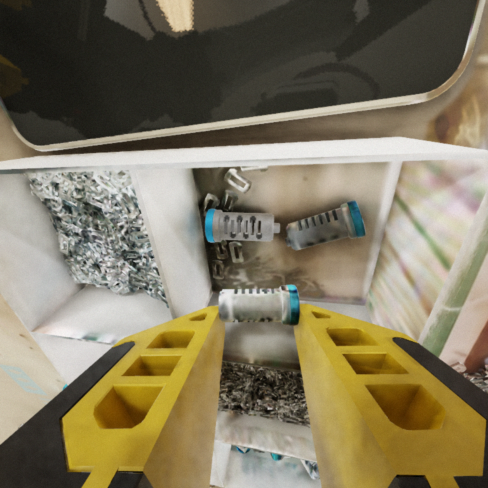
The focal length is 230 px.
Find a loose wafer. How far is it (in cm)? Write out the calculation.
Pixel: (232, 170)
Edge pixels: (226, 172), (250, 188)
Span in pixels = √((250 - 226)² + (188 - 172)²) = 29 px
Real span ≈ 1.2 cm
Distance from the camera = focal length · real span / span in pixels = 230 · 1.2 / 29 = 9.5 cm
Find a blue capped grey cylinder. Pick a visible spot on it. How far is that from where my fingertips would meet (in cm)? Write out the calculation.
Where the fingertips would meet: pixel (258, 315), depth ≈ 9.5 cm
Blue capped grey cylinder: pixel (220, 229), depth ≈ 10.0 cm
Ahead = object depth - fingertip depth = 10.0 - 9.5 = 0.5 cm
Right of the fingertips ≈ -1.6 cm
Down from the fingertips ≈ -3.5 cm
Total distance = √(ahead² + right² + down²) = √(0.5² + (-1.6)² + (-3.5)²) = 3.9 cm
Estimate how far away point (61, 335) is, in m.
0.118
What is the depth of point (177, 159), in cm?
6.8
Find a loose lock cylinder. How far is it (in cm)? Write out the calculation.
Pixel: (273, 305)
Edge pixels: (218, 305), (299, 305)
Span in pixels = 299 - 218 = 81 px
Real span ≈ 2.9 cm
Distance from the camera = focal length · real span / span in pixels = 230 · 2.9 / 81 = 8.2 cm
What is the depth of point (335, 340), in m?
0.072
